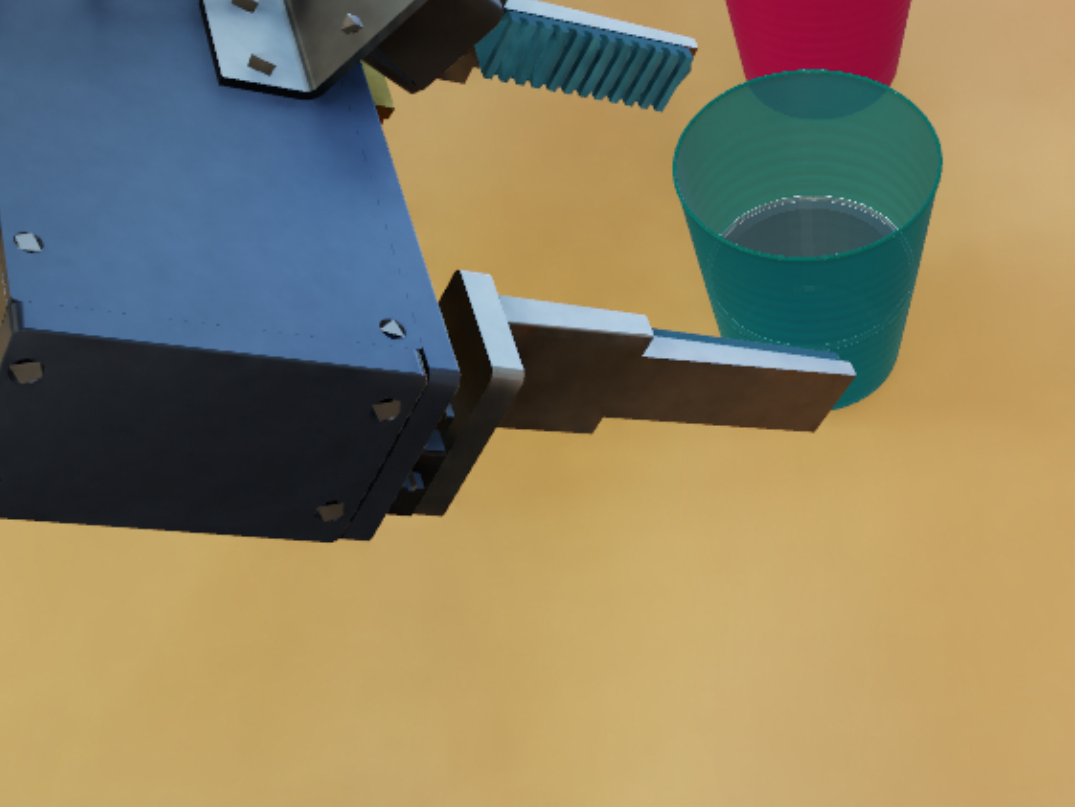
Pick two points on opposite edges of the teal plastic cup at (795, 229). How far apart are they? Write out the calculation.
Actual size ~ 7.0 cm
Endpoints: (680, 202), (921, 260)
Size in the image = sqrt((921 - 680)**2 + (260 - 202)**2) = 248 px
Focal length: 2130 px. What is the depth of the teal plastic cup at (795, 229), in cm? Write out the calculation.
Depth = focal length * actual size / size in the image = 2130 * 7.0 / 248 = 60.1 cm
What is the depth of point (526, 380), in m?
0.39
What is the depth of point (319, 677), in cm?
60.1
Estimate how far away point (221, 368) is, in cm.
32.7
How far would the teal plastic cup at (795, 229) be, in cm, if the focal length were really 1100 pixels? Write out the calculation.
Depth = focal length * actual size / size in the image = 1100 * 7.0 / 248 = 31.0 cm
